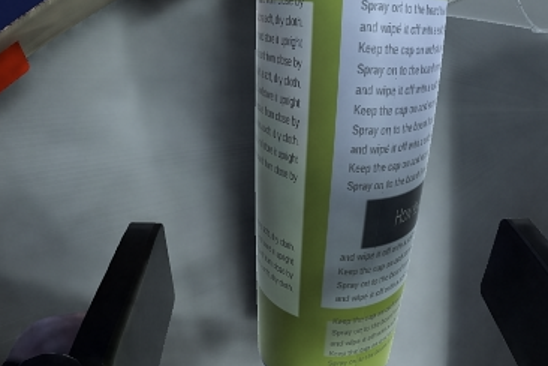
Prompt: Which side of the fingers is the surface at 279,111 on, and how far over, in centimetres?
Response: That's 1.2 centimetres to the left.

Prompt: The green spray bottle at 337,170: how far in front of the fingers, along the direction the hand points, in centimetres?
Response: The green spray bottle at 337,170: 1.1 centimetres.

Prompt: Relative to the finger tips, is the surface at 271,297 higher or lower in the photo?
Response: In the photo, the surface at 271,297 appears lower than the finger tips.

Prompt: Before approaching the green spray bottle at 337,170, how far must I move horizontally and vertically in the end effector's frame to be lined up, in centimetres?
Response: Shift 0.1 centimetres to the right and 1.2 centimetres up.

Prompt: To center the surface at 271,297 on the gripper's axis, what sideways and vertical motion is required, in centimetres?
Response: To line the gripper up with the surface at 271,297 in its own frame, it should move 1.4 centimetres to the left and 3.5 centimetres down.

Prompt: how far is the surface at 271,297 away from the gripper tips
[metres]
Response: Approximately 0.042 metres.

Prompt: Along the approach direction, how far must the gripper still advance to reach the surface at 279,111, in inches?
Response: About 0.8 inches, forward only.

